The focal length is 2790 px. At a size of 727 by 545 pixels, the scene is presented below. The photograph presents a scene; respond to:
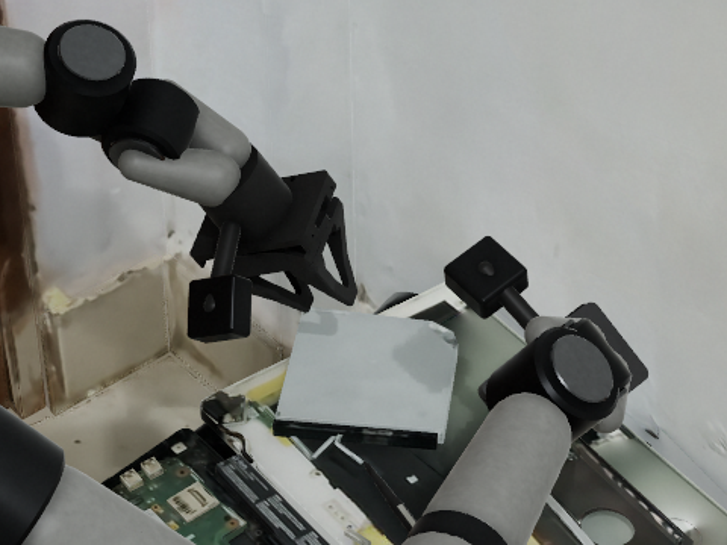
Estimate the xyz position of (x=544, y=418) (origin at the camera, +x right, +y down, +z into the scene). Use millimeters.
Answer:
(107, 86, 1648)

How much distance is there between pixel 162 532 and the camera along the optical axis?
1432 mm

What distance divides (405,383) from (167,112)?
29.6cm

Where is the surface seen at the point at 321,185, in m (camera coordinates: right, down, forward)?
(-0.029, -0.061, 1.960)

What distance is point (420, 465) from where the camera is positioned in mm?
2024

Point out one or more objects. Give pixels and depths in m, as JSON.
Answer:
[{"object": "light grey optical drive", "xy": [391, 403], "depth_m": 2.051}]

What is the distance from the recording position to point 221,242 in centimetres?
193.8

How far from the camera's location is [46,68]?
1.88 meters

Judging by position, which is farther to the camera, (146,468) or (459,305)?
(459,305)

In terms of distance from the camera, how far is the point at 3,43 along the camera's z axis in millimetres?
1877

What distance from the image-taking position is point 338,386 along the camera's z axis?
206.5cm

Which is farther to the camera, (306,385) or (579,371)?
(306,385)

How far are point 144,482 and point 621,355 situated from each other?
15.22 inches

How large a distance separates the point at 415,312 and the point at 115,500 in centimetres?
74.8

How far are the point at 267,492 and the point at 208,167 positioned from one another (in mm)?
244

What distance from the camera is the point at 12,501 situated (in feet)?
4.52

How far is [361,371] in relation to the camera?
2.08m

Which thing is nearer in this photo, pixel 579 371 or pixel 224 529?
pixel 579 371
